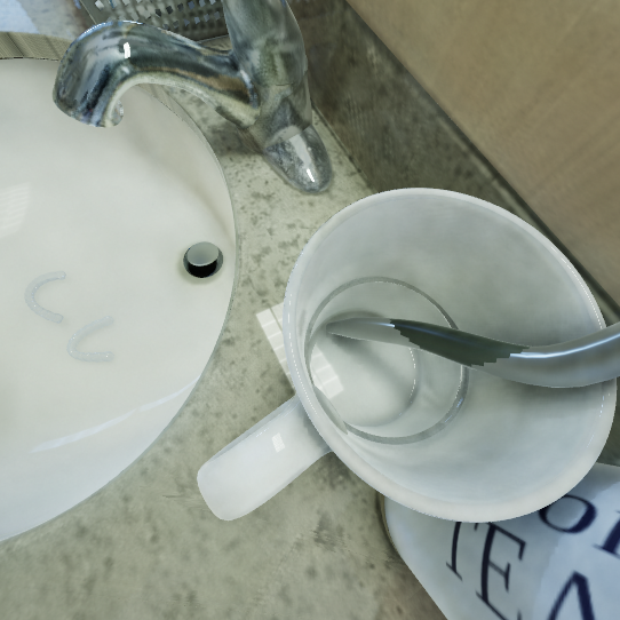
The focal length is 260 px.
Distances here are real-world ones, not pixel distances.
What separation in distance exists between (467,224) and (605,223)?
0.064 meters

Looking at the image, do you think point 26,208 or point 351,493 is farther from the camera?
point 26,208

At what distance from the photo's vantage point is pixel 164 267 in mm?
347

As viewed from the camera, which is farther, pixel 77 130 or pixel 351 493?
pixel 77 130

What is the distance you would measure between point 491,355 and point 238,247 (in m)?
0.171

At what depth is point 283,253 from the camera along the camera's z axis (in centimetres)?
19.9

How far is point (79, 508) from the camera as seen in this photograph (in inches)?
5.24

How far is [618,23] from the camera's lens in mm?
88

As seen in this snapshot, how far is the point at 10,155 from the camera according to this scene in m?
0.309

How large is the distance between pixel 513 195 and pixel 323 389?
13.7cm

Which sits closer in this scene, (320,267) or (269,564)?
(320,267)

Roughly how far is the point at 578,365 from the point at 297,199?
0.198 m

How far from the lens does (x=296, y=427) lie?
0.235 feet

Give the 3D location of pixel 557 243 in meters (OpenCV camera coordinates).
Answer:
(0.114, -0.030, 0.126)

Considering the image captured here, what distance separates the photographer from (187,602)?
12.4cm

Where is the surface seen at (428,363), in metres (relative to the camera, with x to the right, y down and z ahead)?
(0.065, 0.030, 0.144)

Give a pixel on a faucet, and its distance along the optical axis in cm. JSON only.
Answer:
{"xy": [269, 54], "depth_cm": 17.4}

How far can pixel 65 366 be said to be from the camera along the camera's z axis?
273 mm

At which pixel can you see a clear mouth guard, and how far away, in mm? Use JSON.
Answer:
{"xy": [98, 325], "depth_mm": 295}
